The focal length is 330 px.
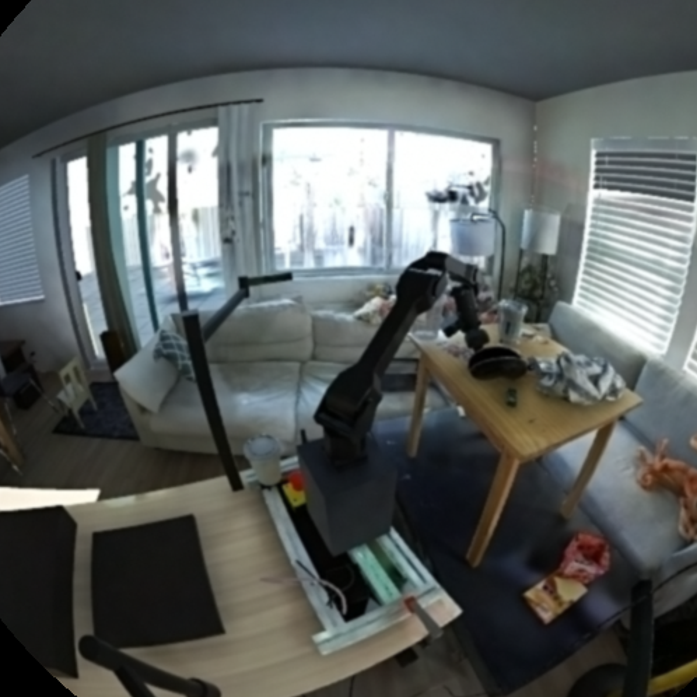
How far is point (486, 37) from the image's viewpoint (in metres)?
1.037

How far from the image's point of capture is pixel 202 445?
170.4 cm

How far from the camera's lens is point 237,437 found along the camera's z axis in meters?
1.627

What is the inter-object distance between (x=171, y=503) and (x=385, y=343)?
708 mm

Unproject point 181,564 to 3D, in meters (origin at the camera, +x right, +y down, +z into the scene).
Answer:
(-0.377, 0.480, 0.552)

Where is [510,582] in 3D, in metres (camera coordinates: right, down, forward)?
(0.466, 0.723, 0.728)

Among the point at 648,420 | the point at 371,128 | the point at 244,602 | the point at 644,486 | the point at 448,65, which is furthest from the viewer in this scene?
the point at 371,128

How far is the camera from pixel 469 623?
25.07 inches

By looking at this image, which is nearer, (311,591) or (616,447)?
(311,591)

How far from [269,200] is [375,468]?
84.87 inches

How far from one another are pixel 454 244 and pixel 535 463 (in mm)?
1601

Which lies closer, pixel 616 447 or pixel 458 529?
pixel 458 529

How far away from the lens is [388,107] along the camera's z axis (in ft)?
6.122

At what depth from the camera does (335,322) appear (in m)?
2.126

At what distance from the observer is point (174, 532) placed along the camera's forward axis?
626mm

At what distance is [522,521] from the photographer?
92.6cm

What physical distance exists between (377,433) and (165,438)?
4.089ft

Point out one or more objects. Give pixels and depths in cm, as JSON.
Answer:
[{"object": "tub", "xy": [266, 454], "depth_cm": 72.0}, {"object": "arc lamp", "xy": [479, 244], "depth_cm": 203.0}]
